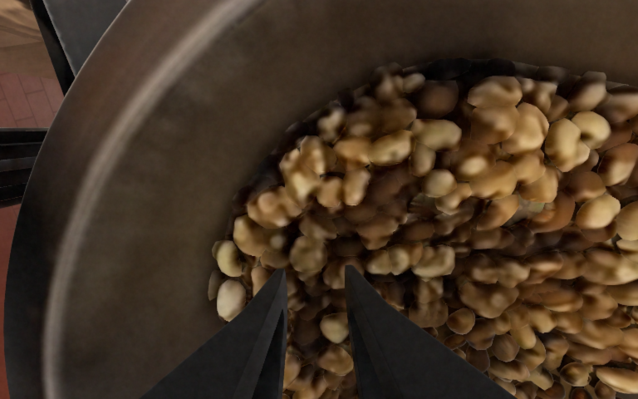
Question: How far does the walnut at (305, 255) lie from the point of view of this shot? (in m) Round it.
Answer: 0.12

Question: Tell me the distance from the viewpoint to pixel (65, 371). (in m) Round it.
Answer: 0.08

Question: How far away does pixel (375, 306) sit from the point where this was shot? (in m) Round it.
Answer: 0.08

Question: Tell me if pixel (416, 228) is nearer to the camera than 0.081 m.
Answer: no

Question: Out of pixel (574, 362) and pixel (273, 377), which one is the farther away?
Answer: pixel (574, 362)

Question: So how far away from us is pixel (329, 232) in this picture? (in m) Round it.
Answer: 0.13

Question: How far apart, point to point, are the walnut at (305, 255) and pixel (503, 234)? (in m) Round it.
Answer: 0.09

